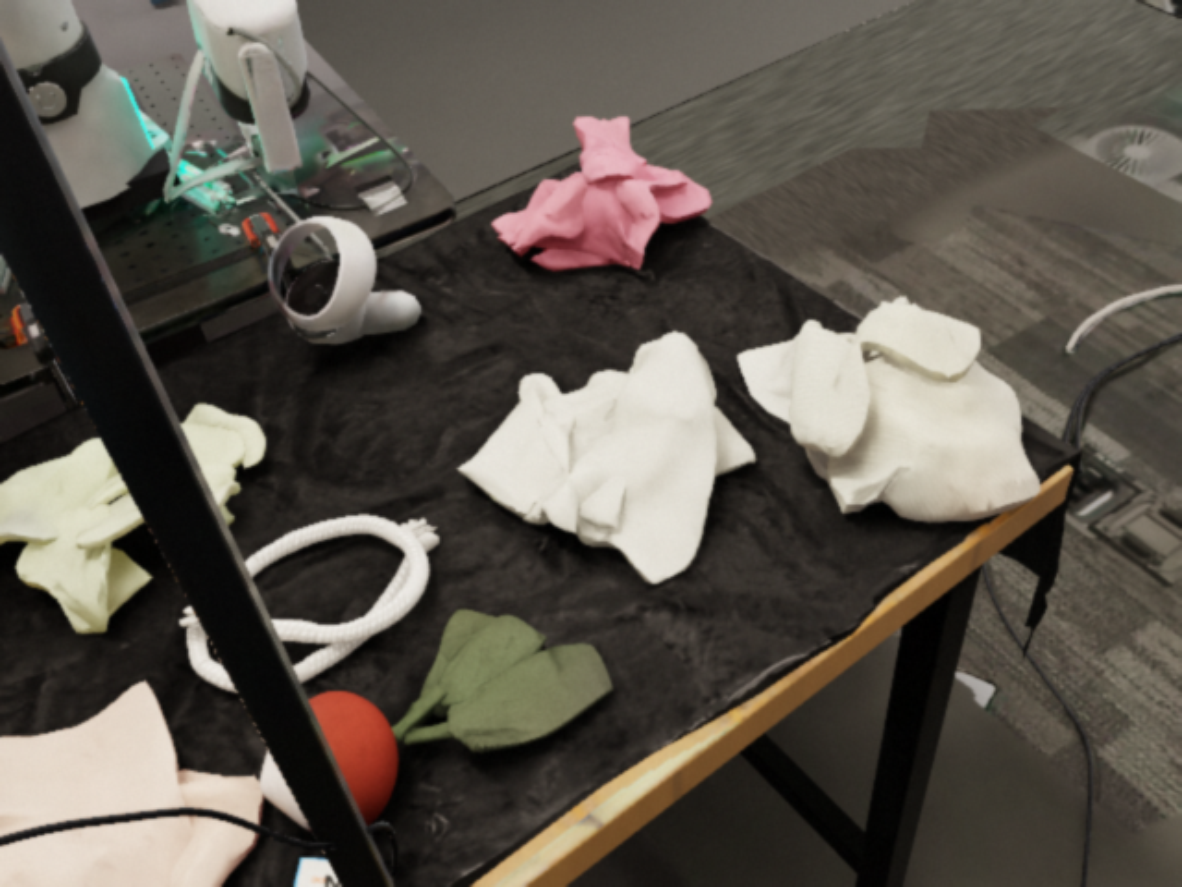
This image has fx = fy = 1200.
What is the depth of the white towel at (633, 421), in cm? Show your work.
Actual size ~ 17.7 cm
Endpoints: (565, 530), (688, 336)
Apparent size = sqrt((688 - 565)**2 + (530 - 336)**2) = 230 px
Distance = focal length * actual size / apparent size = 1200 * 17.7 / 230 = 92.3 cm
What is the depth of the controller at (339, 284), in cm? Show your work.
Actual size ~ 9.0 cm
Endpoints: (290, 323), (374, 258)
Apparent size = sqrt((374 - 290)**2 + (323 - 258)**2) = 106 px
Distance = focal length * actual size / apparent size = 1200 * 9.0 / 106 = 101.9 cm
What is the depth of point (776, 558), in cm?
85.8
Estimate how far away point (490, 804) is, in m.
0.741
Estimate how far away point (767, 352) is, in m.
1.012
